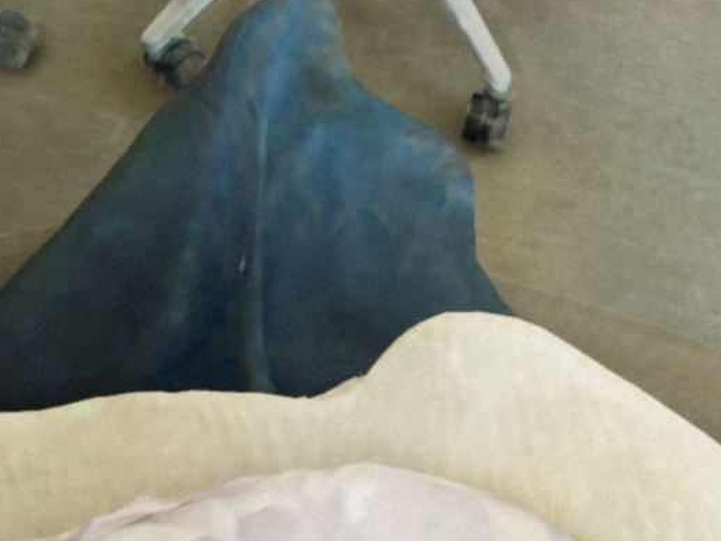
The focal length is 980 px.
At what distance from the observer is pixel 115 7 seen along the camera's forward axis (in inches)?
48.99

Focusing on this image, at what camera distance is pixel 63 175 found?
1154mm

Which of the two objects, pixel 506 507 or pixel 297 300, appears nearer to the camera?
pixel 506 507

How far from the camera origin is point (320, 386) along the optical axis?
0.878ft

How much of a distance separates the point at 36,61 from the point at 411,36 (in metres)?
0.47

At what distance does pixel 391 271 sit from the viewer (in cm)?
33.3

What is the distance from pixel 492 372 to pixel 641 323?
120mm

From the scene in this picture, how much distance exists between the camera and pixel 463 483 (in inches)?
9.27

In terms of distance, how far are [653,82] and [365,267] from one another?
0.98 m

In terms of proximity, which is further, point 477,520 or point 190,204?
point 190,204

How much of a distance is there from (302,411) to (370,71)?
3.337ft

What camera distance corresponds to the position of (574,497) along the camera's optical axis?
0.756 feet

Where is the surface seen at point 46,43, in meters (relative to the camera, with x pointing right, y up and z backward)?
(-0.396, 0.286, -1.222)

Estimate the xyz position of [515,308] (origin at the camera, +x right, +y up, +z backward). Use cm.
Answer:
(5.3, -1.3, -33.8)

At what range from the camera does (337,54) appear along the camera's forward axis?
0.33 metres

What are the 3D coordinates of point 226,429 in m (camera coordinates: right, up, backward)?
(-0.031, -0.037, -0.232)

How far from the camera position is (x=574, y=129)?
118.6 centimetres

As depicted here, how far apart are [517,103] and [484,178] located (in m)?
0.11

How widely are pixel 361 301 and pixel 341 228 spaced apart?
0.03 meters

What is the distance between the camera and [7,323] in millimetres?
276

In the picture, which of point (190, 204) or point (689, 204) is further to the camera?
point (689, 204)

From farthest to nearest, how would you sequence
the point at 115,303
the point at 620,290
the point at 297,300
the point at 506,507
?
the point at 620,290, the point at 297,300, the point at 115,303, the point at 506,507

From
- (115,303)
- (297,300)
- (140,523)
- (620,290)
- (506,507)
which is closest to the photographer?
(140,523)
